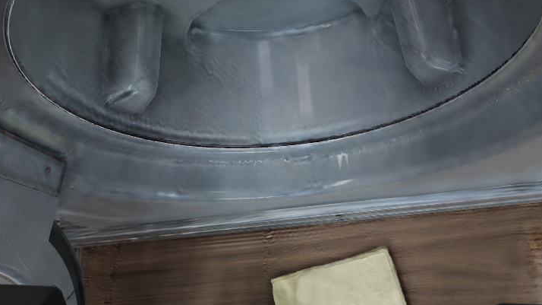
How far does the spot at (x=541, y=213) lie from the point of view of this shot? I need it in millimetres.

393

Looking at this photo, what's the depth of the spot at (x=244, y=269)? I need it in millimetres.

412

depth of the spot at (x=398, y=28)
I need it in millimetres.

281

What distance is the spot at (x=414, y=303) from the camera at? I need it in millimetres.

386

